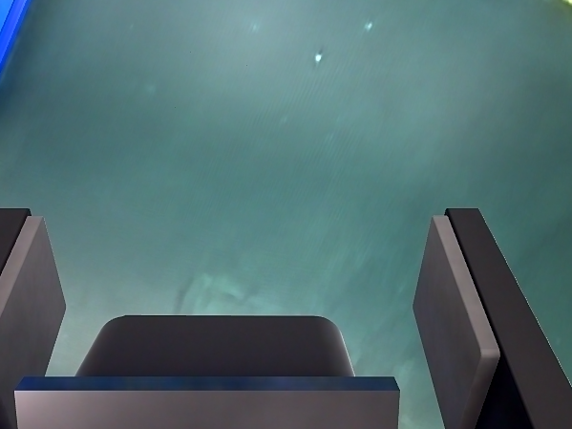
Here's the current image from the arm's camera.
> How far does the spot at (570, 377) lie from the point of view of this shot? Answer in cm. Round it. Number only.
53
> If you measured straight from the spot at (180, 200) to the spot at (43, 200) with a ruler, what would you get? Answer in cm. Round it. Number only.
11
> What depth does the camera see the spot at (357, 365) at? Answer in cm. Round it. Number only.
50
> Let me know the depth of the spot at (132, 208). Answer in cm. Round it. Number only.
50
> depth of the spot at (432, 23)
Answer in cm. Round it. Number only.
60
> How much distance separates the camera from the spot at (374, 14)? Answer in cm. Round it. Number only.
59
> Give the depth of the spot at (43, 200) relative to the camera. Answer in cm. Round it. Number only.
49
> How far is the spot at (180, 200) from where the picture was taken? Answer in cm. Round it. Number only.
51
